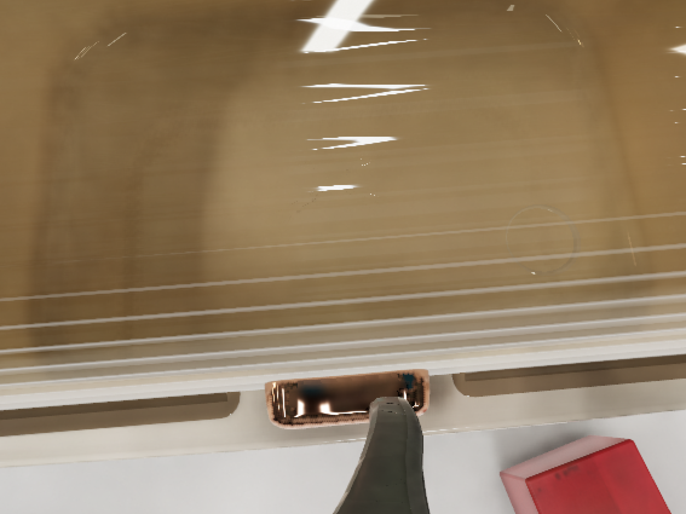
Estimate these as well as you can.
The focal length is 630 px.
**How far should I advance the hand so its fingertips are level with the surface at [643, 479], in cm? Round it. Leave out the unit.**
11

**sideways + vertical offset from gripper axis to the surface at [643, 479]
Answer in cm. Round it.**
8 right, 10 down

